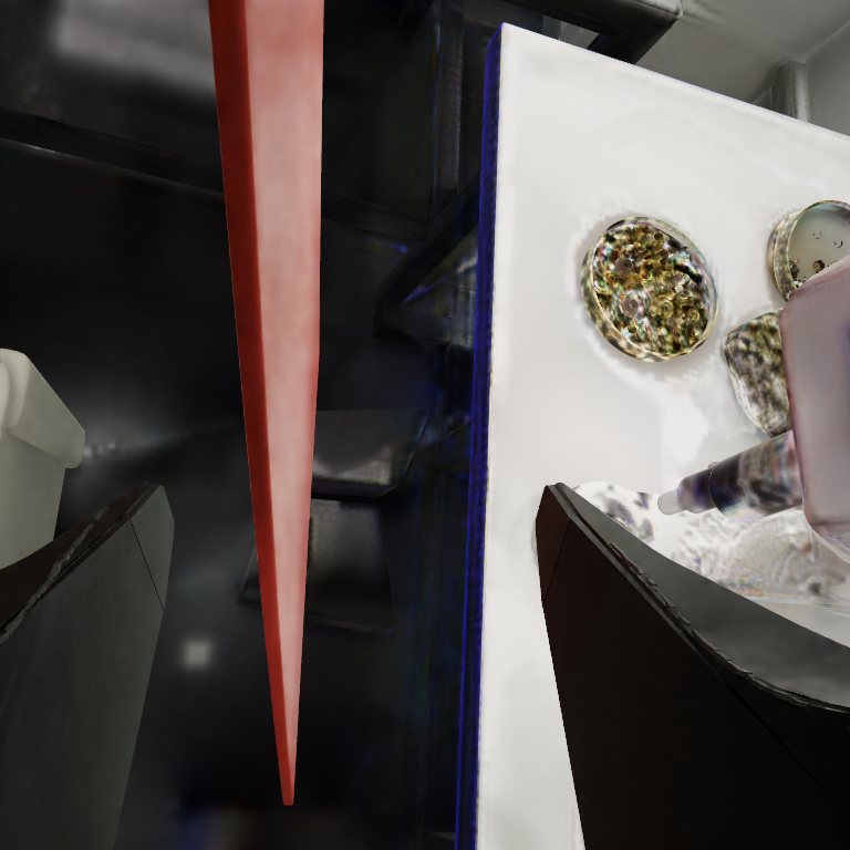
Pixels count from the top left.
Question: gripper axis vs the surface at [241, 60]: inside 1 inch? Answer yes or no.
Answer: No.

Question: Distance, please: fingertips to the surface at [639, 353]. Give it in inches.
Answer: About 17.3 inches.

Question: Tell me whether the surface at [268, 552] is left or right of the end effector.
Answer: Left.

